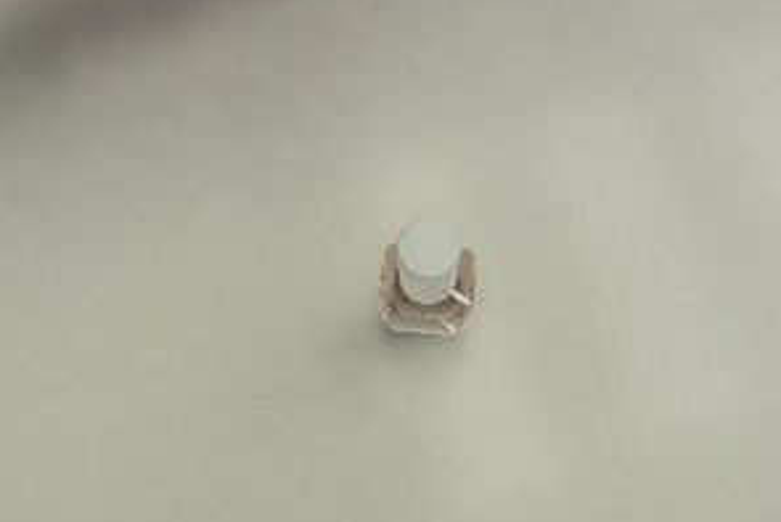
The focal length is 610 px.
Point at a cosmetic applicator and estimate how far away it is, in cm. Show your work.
Position in the image: (438, 263)
Edges: (397, 261), (460, 261)
Span in the image = 460 - 397 = 63 px
Actual span: about 1.4 cm
Depth = focal length * actual span / span in the image = 610 * 1.4 / 63 = 13.6 cm
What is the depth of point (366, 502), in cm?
18.7
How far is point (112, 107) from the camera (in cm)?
23.0
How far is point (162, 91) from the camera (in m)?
0.230
